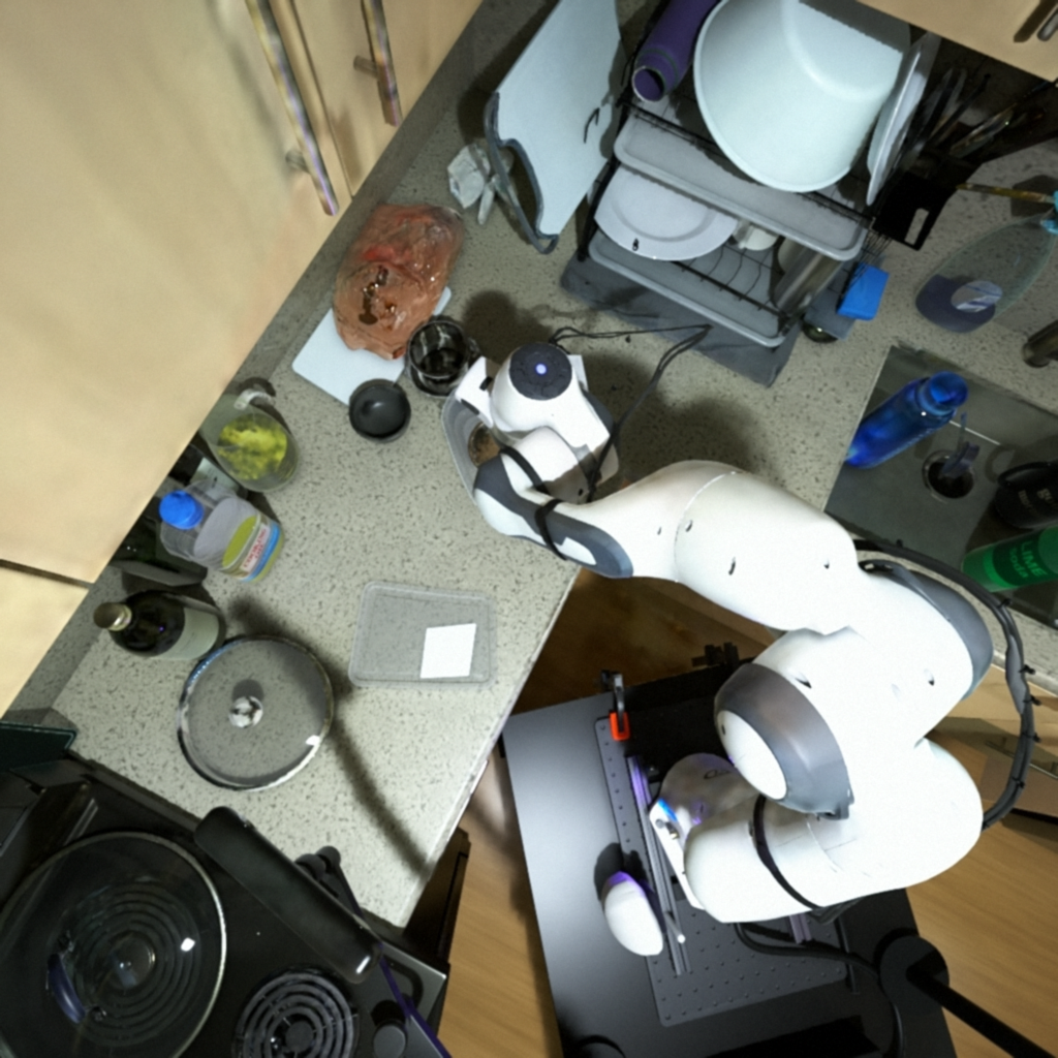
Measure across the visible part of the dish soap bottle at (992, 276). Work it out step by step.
True size ~ 12.8 cm
Edges: (967, 244), (1013, 303)
Size in the image = sqrt((1013 - 967)**2 + (303 - 244)**2) = 75 px
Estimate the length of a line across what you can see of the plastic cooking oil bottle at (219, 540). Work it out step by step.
True size ~ 10.4 cm
Edges: (204, 566), (243, 500)
Size in the image = sqrt((243 - 204)**2 + (566 - 500)**2) = 77 px
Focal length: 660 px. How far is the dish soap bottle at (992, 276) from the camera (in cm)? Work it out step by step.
Depth = focal length * true size / size in the image = 660 * 12.8 / 75 = 112.6 cm
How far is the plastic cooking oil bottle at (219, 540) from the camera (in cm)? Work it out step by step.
Depth = focal length * true size / size in the image = 660 * 10.4 / 77 = 89.1 cm
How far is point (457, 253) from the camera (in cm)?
119.1
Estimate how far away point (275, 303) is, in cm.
51.3
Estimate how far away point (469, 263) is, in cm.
120.9
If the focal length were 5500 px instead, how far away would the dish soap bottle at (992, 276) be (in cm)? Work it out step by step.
Depth = focal length * true size / size in the image = 5500 * 12.8 / 75 = 938.7 cm
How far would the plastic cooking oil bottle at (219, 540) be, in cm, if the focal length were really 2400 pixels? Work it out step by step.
Depth = focal length * true size / size in the image = 2400 * 10.4 / 77 = 324.2 cm
